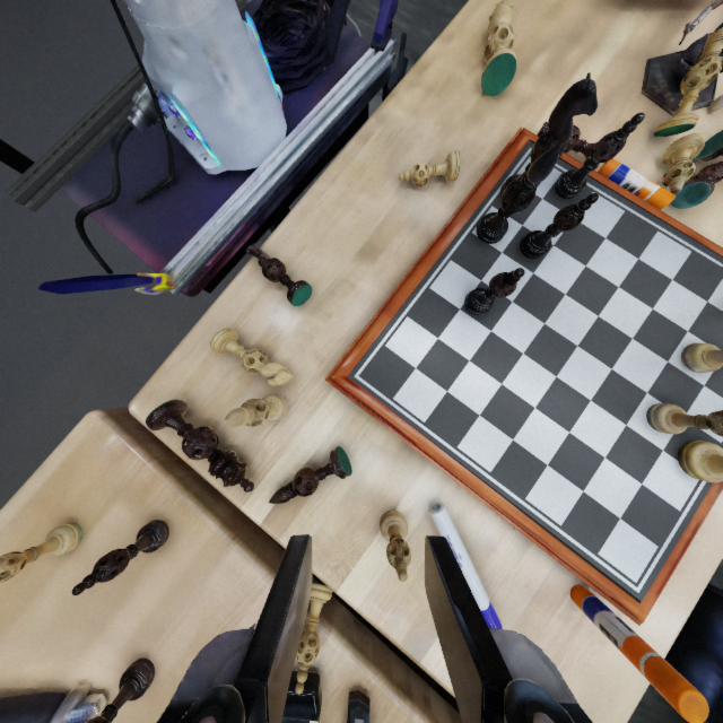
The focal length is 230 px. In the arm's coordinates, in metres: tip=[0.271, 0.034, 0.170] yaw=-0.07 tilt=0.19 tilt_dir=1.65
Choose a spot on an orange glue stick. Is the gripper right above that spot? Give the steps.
Orange glue stick: at (620, 638)
Where the gripper would land: (367, 441)
Offset right in the picture ~ 0.203 m
Offset up in the picture ~ -0.140 m
Picture right, in the arm's axes = (cos(yaw), sin(yaw)) = (cos(-0.07), sin(-0.07)) = (0.998, -0.070)
Picture up, in the arm's axes = (-sin(yaw), cos(yaw)) = (0.070, 0.998)
Move = offset right * picture right + offset up * picture up = 0.203 * (0.998, -0.070) + (-0.140) * (0.070, 0.998) = (0.193, -0.154) m
Target = tip + move = (0.271, 0.034) + (0.193, -0.154) = (0.464, -0.120) m
Length of the move = sqrt(0.193**2 + (-0.154)**2) = 0.247 m
Lined up (within 0.02 m)? 0.247 >= 0.02, so no
